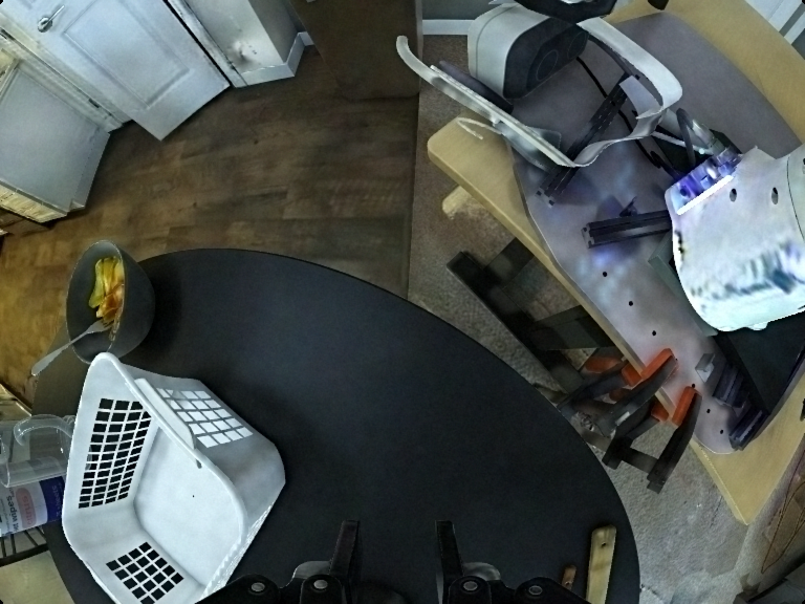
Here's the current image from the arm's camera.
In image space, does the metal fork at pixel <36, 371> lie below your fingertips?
No.
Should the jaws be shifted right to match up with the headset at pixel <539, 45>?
Yes.
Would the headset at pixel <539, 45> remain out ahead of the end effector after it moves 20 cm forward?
No.
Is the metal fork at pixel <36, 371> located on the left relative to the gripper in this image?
Yes.
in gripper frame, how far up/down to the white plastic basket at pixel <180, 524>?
Down 6.2 in.
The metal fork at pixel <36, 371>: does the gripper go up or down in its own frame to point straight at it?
Up.
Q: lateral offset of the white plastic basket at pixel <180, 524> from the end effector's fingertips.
Left 10.2 in.
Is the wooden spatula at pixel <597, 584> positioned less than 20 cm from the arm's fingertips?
No.
